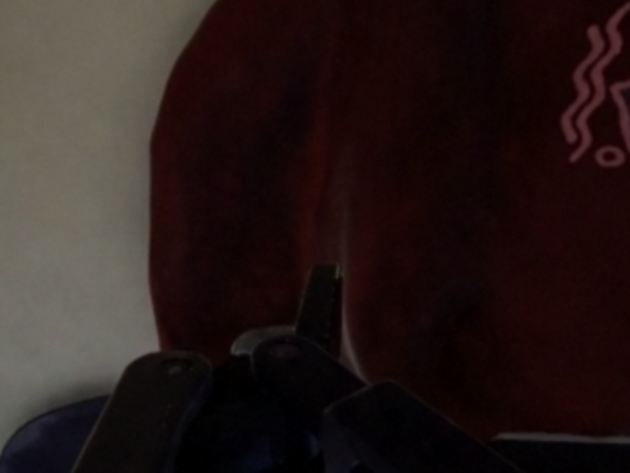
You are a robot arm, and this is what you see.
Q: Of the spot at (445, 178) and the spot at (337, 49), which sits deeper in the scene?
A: Probably the spot at (337, 49).
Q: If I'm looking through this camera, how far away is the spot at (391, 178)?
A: It's 174 mm away.
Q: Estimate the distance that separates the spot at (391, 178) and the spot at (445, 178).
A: Around 15 mm.
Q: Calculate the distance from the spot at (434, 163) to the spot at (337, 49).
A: Best guess: 50 mm.
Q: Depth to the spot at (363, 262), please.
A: 176 mm, roughly.
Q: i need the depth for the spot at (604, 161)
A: It's about 163 mm away.
